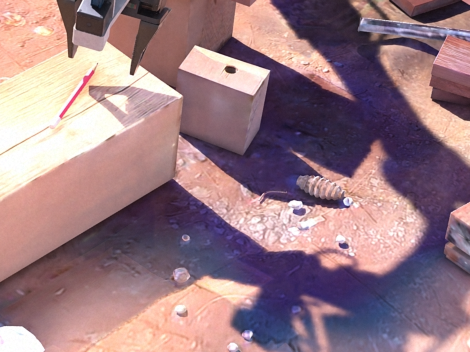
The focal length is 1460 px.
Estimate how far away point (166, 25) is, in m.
1.768
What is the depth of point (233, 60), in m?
1.708
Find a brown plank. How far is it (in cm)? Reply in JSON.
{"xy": [466, 92], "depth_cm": 181.7}
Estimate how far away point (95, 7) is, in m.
1.462
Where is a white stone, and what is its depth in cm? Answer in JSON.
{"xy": [21, 348], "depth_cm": 143.8}
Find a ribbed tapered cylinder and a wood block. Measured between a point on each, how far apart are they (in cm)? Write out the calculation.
Ribbed tapered cylinder: at (321, 190), depth ≈ 168.0 cm
Wood block: at (232, 123), depth ≈ 170.9 cm
Gap in the image plane ≈ 12.9 cm
Depth gap = 170.9 - 168.0 = 2.9 cm
Distance = sqrt(gap in the image plane^2 + depth gap^2) = sqrt(12.9^2 + 2.9^2) = 13.2 cm
